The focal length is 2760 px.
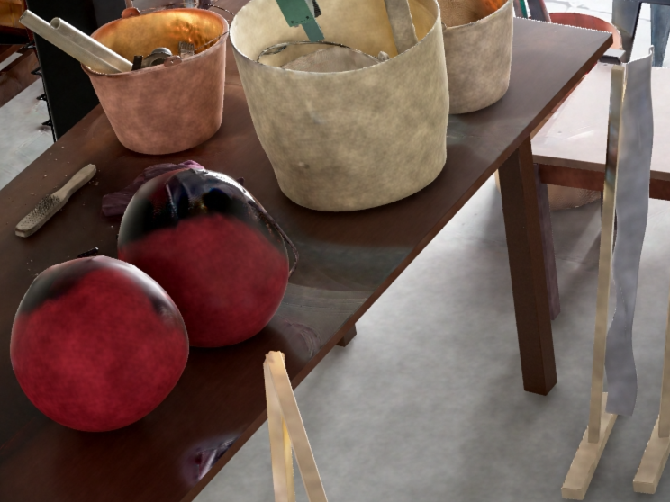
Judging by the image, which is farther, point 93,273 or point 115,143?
point 115,143

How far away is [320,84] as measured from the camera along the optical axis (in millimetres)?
4424

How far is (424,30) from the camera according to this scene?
465.5 centimetres

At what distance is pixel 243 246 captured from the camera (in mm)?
4235

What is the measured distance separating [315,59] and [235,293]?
24.13 inches

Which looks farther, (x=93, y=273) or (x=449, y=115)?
(x=449, y=115)

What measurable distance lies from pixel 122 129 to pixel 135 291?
803 millimetres

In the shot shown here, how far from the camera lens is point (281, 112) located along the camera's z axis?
449.1 cm

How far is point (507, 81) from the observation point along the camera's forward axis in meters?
4.843

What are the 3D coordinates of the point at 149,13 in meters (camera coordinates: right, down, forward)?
(-0.329, -0.422, 4.900)

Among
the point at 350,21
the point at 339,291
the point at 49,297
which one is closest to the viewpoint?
the point at 49,297

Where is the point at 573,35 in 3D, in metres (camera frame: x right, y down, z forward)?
(0.432, -0.391, 4.993)

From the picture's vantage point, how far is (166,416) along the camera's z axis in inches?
164.75

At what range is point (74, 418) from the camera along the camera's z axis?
13.448ft

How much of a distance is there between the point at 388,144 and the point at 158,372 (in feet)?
2.160

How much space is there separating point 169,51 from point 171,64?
0.398 ft

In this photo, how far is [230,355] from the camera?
4.295m
